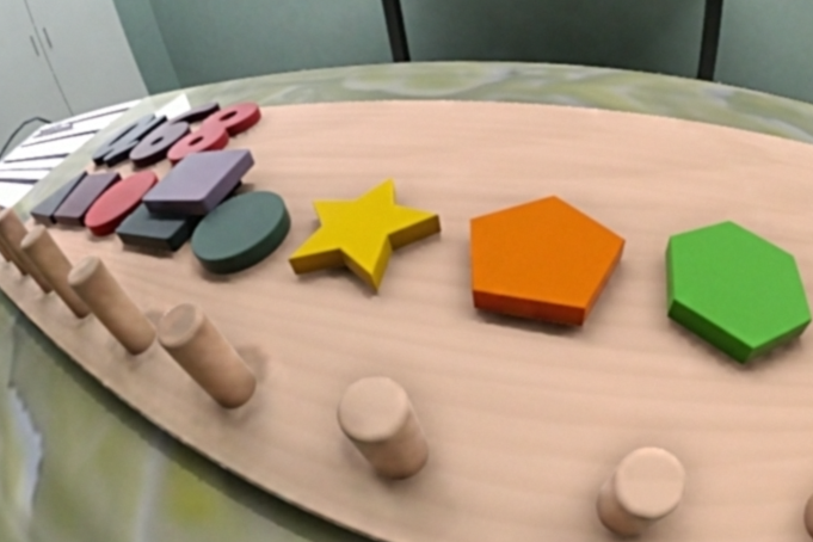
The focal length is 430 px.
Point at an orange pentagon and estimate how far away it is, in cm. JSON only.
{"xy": [511, 268], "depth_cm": 8.6}
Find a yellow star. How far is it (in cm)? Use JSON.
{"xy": [382, 226], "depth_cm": 10.2}
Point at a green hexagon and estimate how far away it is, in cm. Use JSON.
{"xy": [719, 276], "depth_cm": 7.6}
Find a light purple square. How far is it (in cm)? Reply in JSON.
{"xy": [174, 192], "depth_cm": 12.1}
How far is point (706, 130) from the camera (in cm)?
13.0
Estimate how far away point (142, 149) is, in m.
0.178
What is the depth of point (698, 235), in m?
0.085
